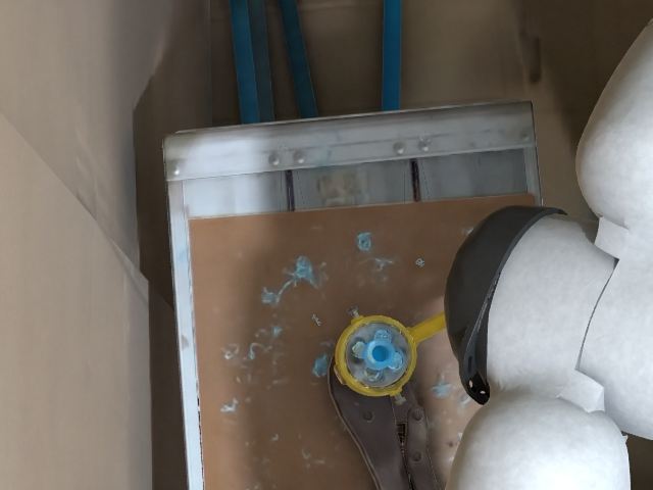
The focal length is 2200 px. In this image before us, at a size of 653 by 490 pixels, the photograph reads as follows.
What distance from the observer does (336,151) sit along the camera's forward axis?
5.543 ft

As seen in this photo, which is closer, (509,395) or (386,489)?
(509,395)

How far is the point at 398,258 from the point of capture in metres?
1.672

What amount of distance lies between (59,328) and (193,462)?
1.135 feet

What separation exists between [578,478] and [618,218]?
0.146m

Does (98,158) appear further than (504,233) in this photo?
Yes

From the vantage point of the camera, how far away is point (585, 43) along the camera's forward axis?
8.055ft

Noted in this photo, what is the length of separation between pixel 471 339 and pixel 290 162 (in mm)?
474

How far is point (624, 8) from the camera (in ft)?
8.068

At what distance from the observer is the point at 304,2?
2480 mm

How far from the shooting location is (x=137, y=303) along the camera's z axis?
1.690m

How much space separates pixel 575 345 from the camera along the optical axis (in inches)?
47.71

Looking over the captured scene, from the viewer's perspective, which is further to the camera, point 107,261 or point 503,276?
point 107,261

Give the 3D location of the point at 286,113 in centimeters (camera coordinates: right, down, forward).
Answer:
(-4.5, -14.7, 246.0)

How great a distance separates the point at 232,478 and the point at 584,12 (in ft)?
3.239

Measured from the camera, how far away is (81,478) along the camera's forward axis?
1.405 metres

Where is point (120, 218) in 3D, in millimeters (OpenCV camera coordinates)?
(-159, -20, 1694)

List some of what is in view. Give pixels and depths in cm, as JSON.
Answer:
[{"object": "long blue pipe", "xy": [245, 103], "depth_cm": 238.2}, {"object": "pipe threading die", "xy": [349, 355], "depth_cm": 157.0}, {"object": "blue pipe fitting", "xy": [378, 355], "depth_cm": 161.3}]
